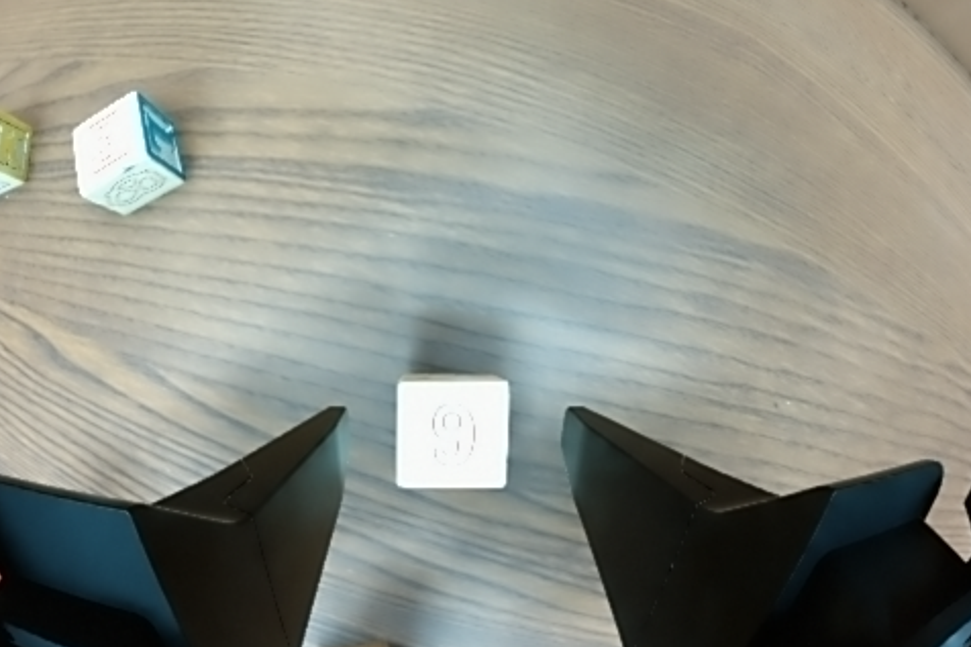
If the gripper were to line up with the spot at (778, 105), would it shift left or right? Right
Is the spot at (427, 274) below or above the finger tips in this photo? Above
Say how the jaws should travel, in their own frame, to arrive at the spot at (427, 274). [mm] Left: 7 mm, up: 23 mm and forward: 61 mm
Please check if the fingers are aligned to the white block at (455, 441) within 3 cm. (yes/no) Yes
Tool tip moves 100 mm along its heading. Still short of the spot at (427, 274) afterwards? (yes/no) No
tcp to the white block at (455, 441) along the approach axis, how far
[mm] 15 mm
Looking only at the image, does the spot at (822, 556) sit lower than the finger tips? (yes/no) Yes
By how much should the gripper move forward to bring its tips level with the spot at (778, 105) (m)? 0.089 m
